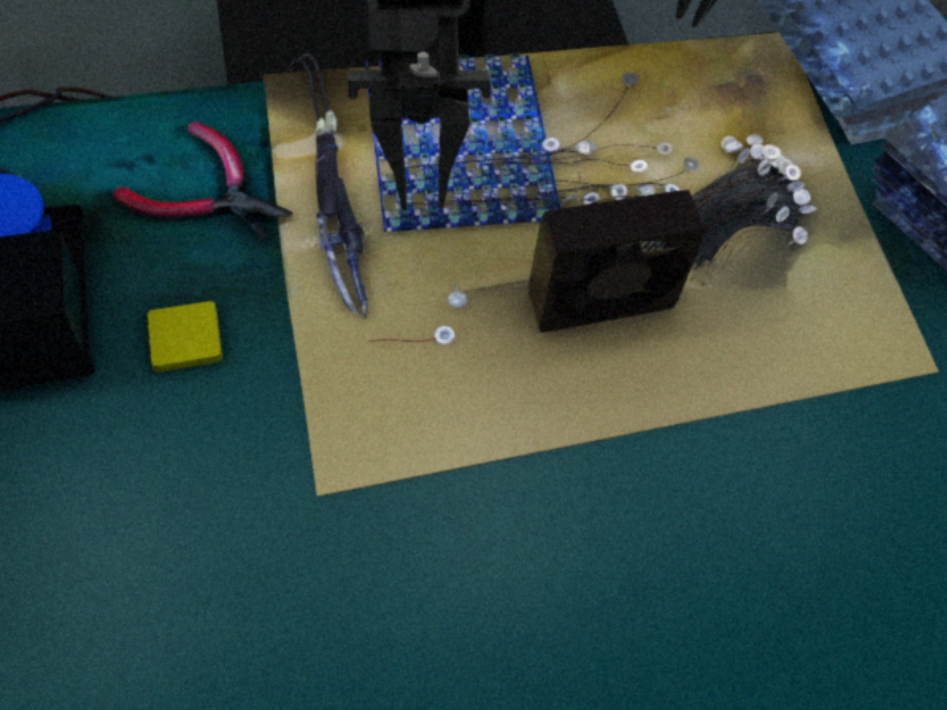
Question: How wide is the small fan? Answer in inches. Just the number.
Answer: 5.4

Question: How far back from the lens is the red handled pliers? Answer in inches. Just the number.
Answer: 38.7

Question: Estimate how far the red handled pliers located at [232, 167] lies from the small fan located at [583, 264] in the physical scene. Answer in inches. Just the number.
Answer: 12.5

